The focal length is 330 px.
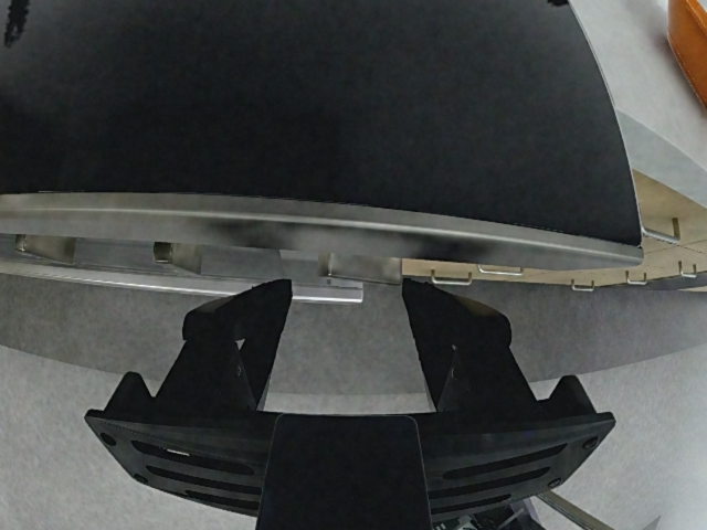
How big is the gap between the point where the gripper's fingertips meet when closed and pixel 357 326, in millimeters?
731

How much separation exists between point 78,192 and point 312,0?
0.236 feet

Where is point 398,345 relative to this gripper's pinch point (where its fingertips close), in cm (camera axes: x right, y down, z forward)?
(12.8, 21.2, 72.7)

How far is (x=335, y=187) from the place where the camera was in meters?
0.06

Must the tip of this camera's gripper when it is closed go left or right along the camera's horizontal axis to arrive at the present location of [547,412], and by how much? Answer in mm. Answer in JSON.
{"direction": "right", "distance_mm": 61}

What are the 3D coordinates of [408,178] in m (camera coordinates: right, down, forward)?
(0.011, -0.017, 0.064)

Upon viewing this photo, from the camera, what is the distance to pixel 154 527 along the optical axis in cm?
68.6

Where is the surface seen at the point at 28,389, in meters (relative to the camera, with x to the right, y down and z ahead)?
(-1.060, 0.405, 0.666)

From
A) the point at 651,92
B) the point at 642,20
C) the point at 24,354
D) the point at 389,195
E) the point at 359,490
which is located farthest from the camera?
the point at 24,354

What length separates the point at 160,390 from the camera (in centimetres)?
7.6

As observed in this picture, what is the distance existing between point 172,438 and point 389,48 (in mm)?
106

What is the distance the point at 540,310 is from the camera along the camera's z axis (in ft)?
3.31

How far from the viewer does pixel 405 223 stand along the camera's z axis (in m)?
0.06

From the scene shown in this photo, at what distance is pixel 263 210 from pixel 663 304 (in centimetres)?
194.6

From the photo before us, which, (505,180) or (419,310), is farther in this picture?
(419,310)

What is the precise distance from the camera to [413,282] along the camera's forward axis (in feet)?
0.54

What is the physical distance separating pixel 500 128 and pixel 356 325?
0.84 m

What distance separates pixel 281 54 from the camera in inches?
2.48

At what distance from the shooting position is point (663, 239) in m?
0.23

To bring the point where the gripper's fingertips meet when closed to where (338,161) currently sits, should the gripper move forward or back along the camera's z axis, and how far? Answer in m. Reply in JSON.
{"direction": "back", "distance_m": 0.116}

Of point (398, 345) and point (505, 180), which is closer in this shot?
point (505, 180)

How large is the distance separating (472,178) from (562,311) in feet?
3.98

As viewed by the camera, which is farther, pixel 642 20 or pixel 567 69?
pixel 642 20

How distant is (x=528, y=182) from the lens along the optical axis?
0.07 metres

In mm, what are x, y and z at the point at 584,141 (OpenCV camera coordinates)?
(67, -36, 77)

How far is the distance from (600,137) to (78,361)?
1146 millimetres

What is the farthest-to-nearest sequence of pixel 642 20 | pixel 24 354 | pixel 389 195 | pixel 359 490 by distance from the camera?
pixel 24 354 → pixel 642 20 → pixel 389 195 → pixel 359 490
